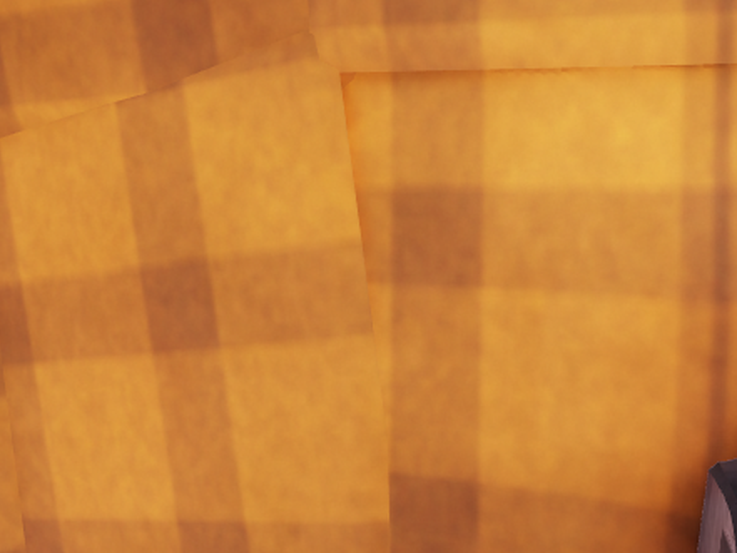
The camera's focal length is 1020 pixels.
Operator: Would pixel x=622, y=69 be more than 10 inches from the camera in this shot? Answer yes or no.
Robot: No.
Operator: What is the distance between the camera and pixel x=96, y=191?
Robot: 6.6 inches.
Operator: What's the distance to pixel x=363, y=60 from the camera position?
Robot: 5.6 inches.
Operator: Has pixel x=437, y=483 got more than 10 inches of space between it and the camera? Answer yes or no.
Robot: No.
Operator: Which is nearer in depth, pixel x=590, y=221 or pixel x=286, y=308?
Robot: Pixel x=590, y=221.
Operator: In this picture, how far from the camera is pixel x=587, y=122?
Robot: 5.2 inches.
